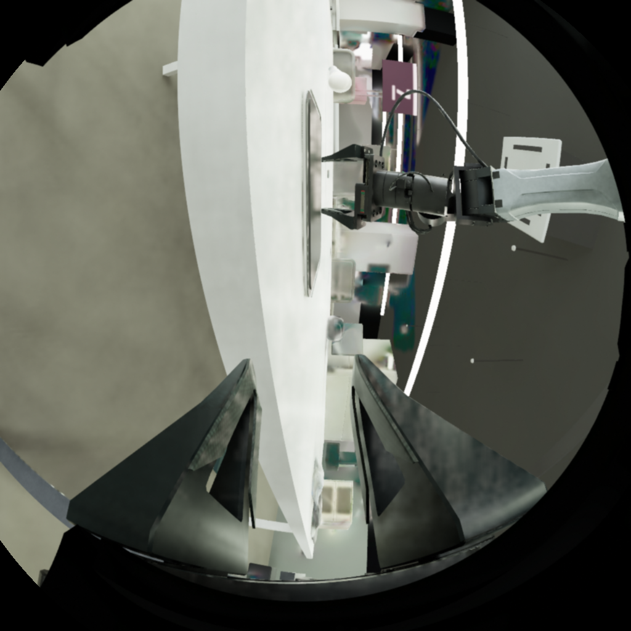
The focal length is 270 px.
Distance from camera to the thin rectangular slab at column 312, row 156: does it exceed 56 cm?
No.
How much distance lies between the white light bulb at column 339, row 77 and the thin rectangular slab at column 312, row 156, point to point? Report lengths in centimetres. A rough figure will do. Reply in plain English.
It's about 54 cm.
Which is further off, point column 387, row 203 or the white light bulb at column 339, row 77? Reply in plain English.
The white light bulb at column 339, row 77 is the farther one.
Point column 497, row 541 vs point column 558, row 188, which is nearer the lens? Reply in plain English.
Point column 497, row 541 is nearer.
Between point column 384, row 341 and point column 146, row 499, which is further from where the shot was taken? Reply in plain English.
Point column 384, row 341 lies farther out.
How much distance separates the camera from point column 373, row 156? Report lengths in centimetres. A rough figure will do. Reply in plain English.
Somewhere near 32 cm.
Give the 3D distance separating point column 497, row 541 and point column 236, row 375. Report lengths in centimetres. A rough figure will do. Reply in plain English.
Just about 8 cm.
